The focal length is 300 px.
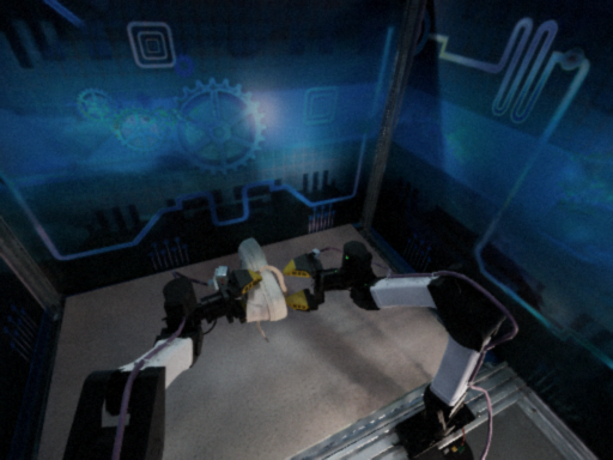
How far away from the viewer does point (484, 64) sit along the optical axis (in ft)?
2.486

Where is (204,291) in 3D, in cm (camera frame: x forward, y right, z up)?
(103.4, -35.4, -21.3)

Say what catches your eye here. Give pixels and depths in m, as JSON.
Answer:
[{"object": "white shoe", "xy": [259, 297], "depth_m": 0.672}]

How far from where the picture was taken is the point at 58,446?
67.8 cm

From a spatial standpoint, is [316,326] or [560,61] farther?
[316,326]

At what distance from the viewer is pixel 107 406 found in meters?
0.393

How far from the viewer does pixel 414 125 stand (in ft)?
3.323

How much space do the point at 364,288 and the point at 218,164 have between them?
590mm

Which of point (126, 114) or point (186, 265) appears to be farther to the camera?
point (186, 265)

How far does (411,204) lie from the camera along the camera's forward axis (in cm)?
111.4

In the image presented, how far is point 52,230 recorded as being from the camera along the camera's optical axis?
2.822ft

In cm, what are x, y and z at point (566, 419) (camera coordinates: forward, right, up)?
(76.8, 66.9, -48.8)

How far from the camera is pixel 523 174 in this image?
0.731 meters

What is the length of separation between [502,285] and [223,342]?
826mm

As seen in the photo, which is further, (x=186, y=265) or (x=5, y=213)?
(x=186, y=265)

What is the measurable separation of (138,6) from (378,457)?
3.788 feet

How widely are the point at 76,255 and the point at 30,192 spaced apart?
23.6 cm

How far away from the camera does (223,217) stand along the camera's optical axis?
3.524 feet
